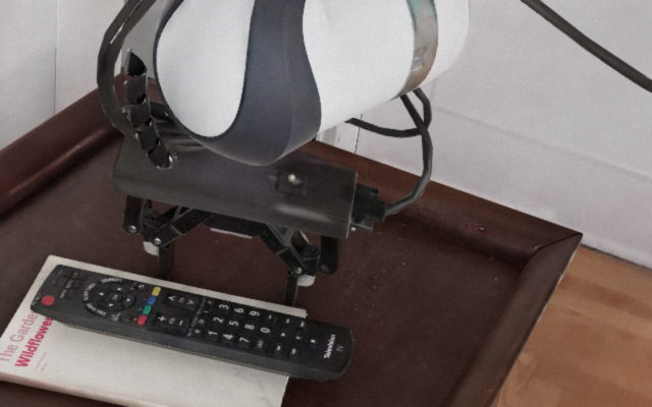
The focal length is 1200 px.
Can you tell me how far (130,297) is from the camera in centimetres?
79.3

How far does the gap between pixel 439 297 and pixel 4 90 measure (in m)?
0.483

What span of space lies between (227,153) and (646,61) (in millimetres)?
1514

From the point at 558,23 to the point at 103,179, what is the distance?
0.552 meters

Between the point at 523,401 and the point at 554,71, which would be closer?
the point at 523,401

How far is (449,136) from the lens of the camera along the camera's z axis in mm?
2202

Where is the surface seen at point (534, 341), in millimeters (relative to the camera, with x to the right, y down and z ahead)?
(336, 223, 1944)

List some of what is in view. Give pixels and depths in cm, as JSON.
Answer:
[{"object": "black remote", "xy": [304, 347], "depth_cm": 77.7}]

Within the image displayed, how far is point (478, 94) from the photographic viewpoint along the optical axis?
7.023ft

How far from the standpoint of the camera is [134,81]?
574 millimetres

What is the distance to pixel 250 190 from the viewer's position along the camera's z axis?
68.9 cm

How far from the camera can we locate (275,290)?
87.6 centimetres

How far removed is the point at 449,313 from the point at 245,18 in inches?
15.32

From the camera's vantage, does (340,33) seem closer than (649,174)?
Yes

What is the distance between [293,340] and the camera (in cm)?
78.1

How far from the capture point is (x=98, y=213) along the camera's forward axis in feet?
3.046

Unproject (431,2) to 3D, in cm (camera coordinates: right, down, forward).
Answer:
(5.5, -10.4, 62.4)

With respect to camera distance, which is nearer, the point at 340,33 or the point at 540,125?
the point at 340,33
